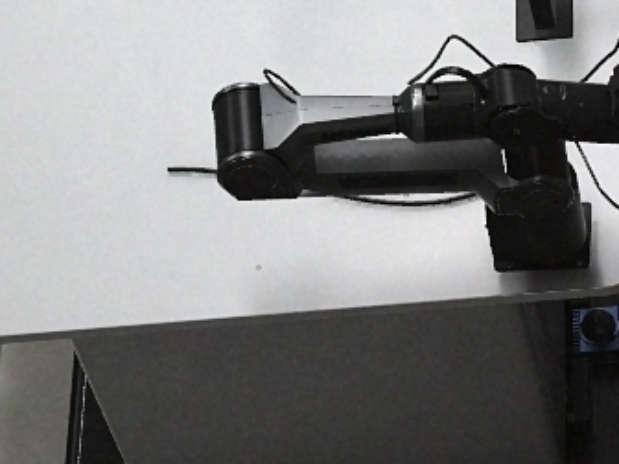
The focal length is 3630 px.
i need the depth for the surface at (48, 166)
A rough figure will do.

3.8 m

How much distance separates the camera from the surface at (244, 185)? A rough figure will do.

3.4 m

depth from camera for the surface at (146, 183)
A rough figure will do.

3.7 m

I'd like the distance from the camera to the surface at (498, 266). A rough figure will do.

3.6 m

